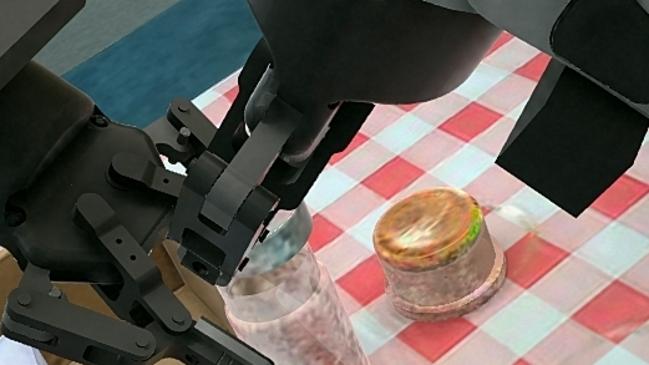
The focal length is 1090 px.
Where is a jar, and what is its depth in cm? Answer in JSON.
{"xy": [451, 299], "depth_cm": 71.1}
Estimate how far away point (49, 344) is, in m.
0.434
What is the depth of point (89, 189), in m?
0.456
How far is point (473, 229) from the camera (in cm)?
69.7
